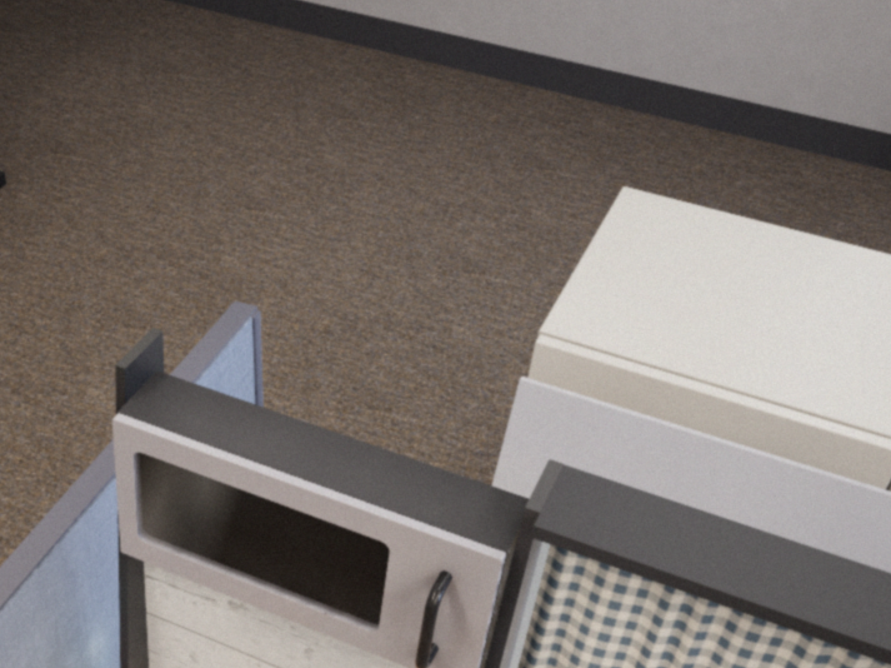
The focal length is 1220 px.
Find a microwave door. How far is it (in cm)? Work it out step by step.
Position in the image: (408, 602)
Edges: (116, 488), (489, 623)
Apparent size = sqrt((489 - 116)^2 + (623 - 488)^2) = 397 px
Real size ≈ 31.7 cm
Distance = focal length * real size / apparent size = 1220 * 31.7 / 397 = 97.4 cm
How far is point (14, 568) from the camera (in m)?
1.16
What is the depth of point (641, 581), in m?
0.88
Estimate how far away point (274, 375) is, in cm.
264.9
